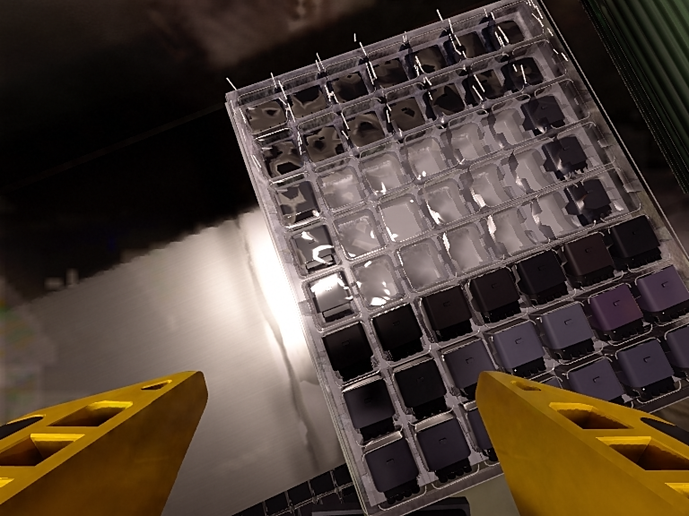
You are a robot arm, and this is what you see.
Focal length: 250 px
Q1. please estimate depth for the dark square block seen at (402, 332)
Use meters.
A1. ~0.281 meters

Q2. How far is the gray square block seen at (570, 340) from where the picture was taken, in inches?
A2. ~10.9 inches

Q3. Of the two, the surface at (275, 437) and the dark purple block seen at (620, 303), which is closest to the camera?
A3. The dark purple block seen at (620, 303)

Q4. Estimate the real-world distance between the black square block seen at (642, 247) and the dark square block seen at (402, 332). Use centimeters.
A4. ~29.7 centimeters

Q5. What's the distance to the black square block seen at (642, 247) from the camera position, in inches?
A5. ~11.4 inches

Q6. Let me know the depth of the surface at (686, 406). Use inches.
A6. ~24.3 inches

